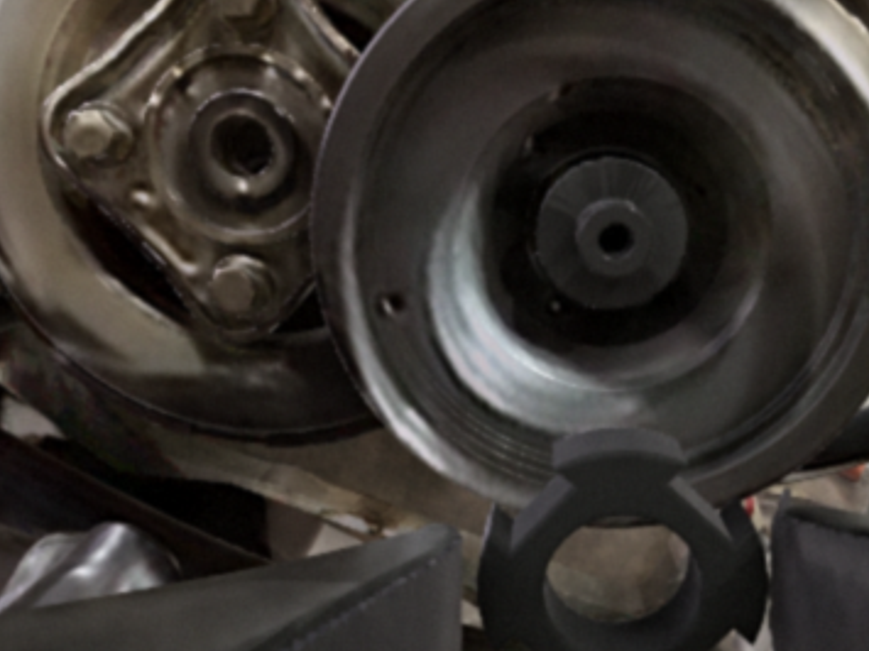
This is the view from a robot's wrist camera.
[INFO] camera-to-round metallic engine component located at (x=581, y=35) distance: 130 millimeters
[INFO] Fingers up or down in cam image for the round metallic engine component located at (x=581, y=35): up
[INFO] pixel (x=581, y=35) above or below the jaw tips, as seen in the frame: above
